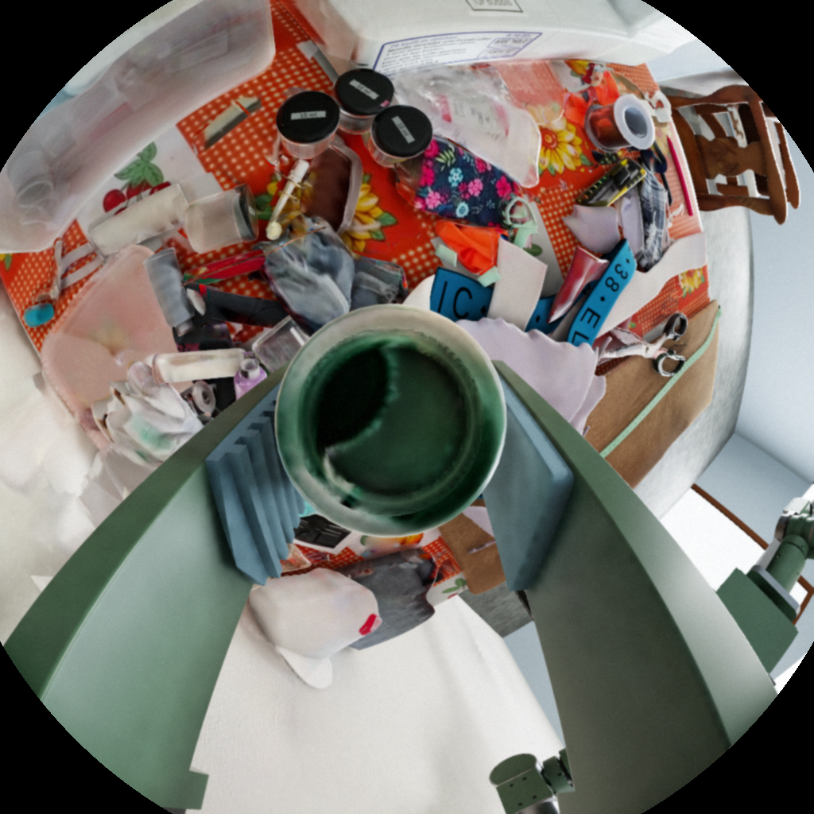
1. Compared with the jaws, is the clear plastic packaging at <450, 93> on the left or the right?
right
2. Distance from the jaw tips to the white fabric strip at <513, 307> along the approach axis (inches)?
8.0 inches
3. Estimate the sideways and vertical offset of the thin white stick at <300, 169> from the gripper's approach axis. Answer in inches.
left by 2.9 inches; up by 4.5 inches
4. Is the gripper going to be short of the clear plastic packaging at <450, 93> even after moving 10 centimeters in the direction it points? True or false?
true
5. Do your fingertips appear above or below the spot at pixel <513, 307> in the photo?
below
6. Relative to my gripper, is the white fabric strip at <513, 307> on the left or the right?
right
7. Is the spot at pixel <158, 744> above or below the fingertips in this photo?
below
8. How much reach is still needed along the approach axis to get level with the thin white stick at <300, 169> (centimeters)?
15.8 centimeters
